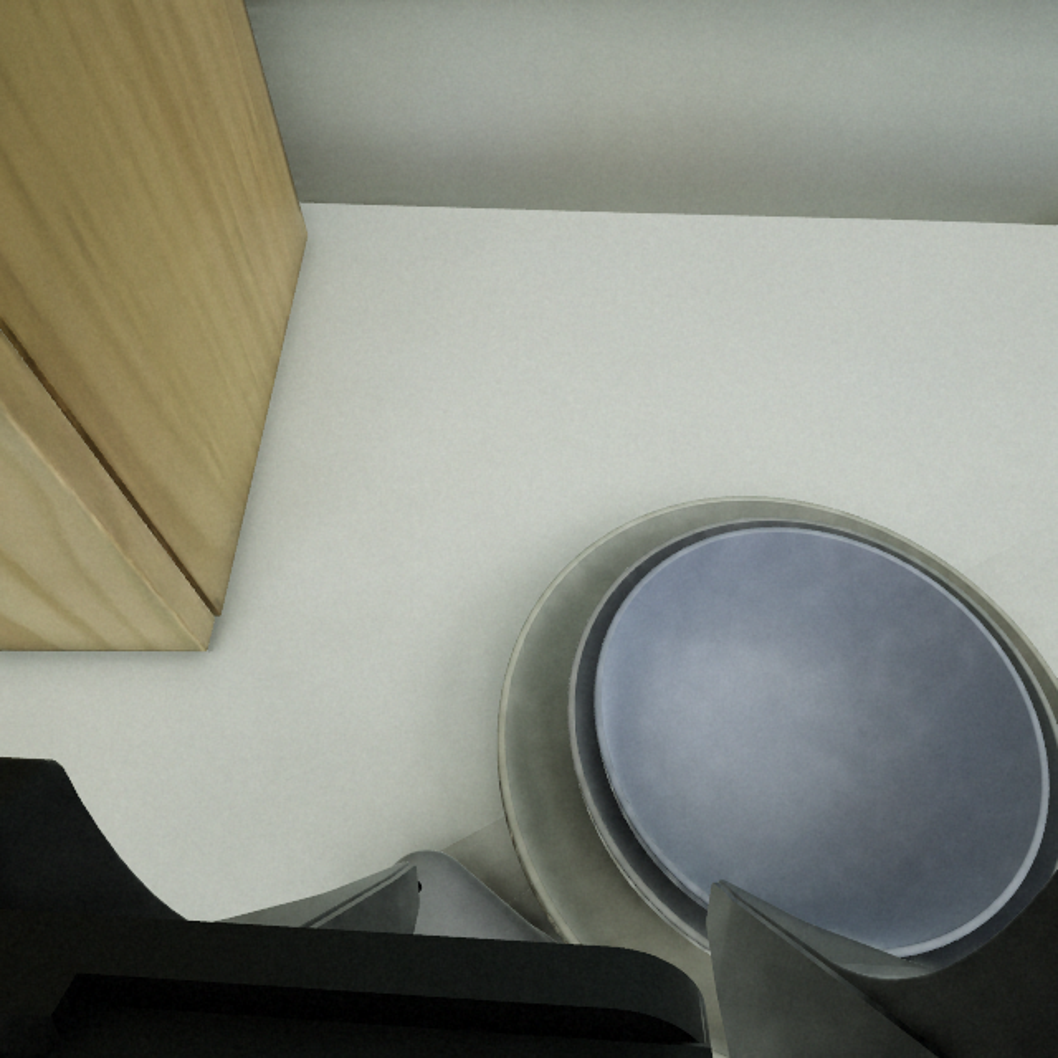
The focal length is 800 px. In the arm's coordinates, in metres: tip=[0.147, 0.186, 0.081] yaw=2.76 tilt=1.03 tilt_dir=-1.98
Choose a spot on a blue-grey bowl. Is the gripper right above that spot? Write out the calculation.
Blue-grey bowl: pixel (721, 693)
Where the gripper would land: (540, 954)
Offset right in the picture ≈ 0.073 m
Offset up in the picture ≈ 0.103 m
Picture right, in the arm's axes = (cos(yaw), sin(yaw)) = (cos(2.76), sin(2.76)) = (-0.928, 0.372)
Picture up, in the arm's axes = (-sin(yaw), cos(yaw)) = (-0.372, -0.928)
Move = offset right × picture right + offset up × picture up = 0.073 × (-0.928, 0.372) + 0.103 × (-0.372, -0.928) = (-0.106, -0.068) m
Goal = tip + move = (0.147, 0.186) + (-0.106, -0.068) = (0.041, 0.118) m
Length of the move = √((-0.106)² + (-0.068)²) = 0.126 m
Lined up (within 0.02 m)? 0.126 ≥ 0.02, so no
